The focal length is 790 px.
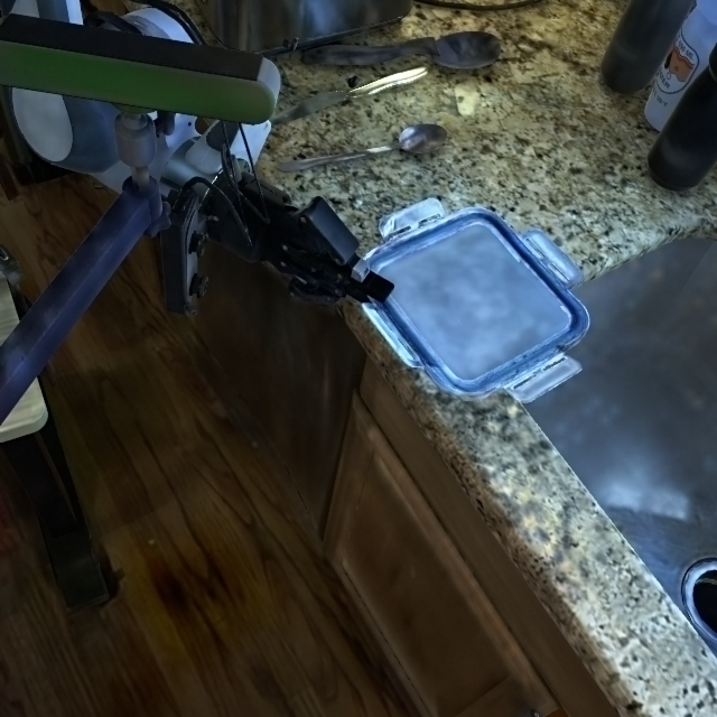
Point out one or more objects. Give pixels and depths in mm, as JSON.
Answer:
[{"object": "blue container lid", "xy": [477, 318], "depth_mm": 731}, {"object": "power cord", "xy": [477, 9], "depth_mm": 1075}, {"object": "dinner knife", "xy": [314, 105], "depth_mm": 946}, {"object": "cabinet door", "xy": [444, 618], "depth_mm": 1036}, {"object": "dark serving spoon", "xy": [480, 54], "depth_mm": 1018}, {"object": "metal spoon", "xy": [411, 140], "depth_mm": 934}]

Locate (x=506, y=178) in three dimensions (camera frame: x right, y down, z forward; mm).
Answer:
(173, -210, 925)

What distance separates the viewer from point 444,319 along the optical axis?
2.376 ft

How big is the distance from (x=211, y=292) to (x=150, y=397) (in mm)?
379

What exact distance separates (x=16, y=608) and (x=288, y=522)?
0.535 m

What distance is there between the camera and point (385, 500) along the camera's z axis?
1.048 metres

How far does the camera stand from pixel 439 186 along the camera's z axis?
2.975ft

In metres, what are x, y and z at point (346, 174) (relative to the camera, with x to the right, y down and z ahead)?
(-0.013, -0.209, 0.900)

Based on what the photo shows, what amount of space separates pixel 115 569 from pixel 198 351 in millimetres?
516

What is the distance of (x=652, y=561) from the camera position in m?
0.969

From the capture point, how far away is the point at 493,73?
1.018m

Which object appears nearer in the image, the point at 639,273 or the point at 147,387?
the point at 639,273

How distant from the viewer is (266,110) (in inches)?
18.45

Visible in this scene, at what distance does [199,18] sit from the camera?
3.307ft

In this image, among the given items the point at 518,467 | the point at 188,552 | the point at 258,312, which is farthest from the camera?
the point at 188,552

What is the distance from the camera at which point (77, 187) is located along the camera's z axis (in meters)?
2.017

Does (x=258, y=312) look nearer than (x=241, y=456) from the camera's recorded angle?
Yes

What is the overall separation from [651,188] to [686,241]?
0.316ft
